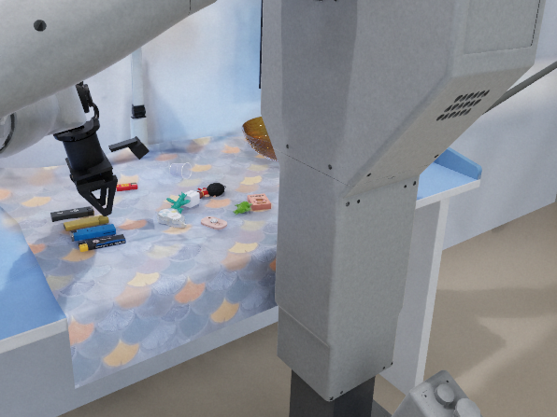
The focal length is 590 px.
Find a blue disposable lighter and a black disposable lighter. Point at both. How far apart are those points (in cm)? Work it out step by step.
Blue disposable lighter: at (105, 228), depth: about 112.2 cm
Black disposable lighter: at (76, 215), depth: about 117.4 cm
Offset across the image: about 7.9 cm
Depth offset = 117.4 - 112.2 = 5.2 cm
Distance = sqrt(offset across the image^2 + depth offset^2) = sqrt(7.9^2 + 5.2^2) = 9.5 cm
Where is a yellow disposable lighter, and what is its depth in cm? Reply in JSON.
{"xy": [101, 219], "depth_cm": 115.6}
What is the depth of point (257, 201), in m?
1.27
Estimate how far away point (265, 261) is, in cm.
110.9
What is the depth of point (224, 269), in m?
1.05
